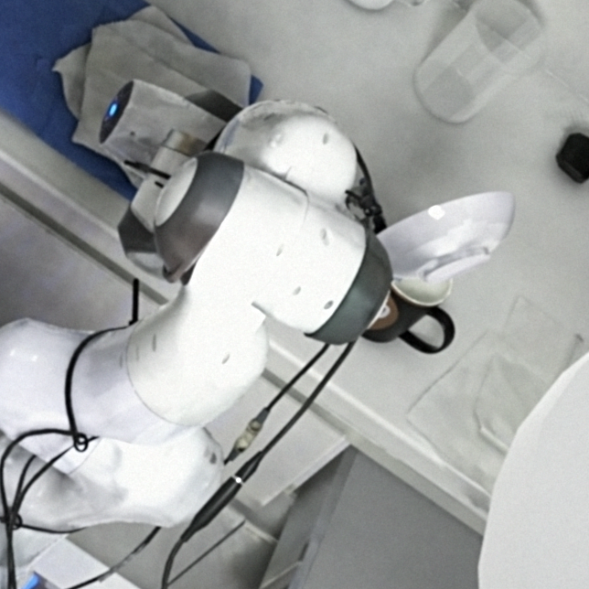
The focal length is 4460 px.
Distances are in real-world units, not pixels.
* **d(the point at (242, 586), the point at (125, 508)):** 0.79m
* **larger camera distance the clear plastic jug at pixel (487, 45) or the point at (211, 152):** The clear plastic jug at pixel (487, 45)
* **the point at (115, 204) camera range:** 4.56m
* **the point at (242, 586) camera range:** 4.88m
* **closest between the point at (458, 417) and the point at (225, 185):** The point at (225, 185)
